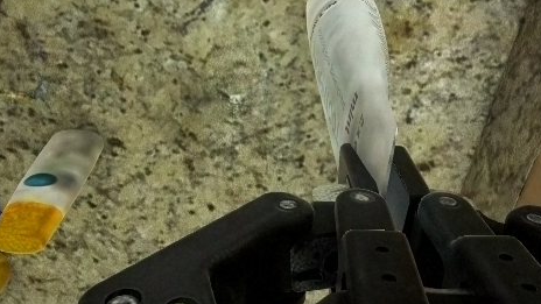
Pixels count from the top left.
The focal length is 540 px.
Prompt: The white bottle at x=65, y=148 closer than 700 millimeters to the lens?
Response: Yes.

Prompt: Point x=61, y=125 is how far from the camera? (Unit: mm)
Response: 408 millimeters.

Prompt: depth of point x=280, y=2
(Unit: mm)
Response: 356 millimeters.

Prompt: Depth estimate for point x=398, y=175, please. (Unit: mm)
Response: 150 millimeters.

Prompt: What distance separates point x=226, y=26 from the camera? (Unit: mm)
Response: 365 millimeters.

Prompt: What's the depth to point x=104, y=295? (Unit: mm)
Response: 90 millimeters.

Prompt: Need depth of point x=78, y=97 from the camera. (Unit: mm)
Response: 396 millimeters.

Prompt: Depth of point x=98, y=142 from the viewer? (Unit: mm)
Response: 404 millimeters.

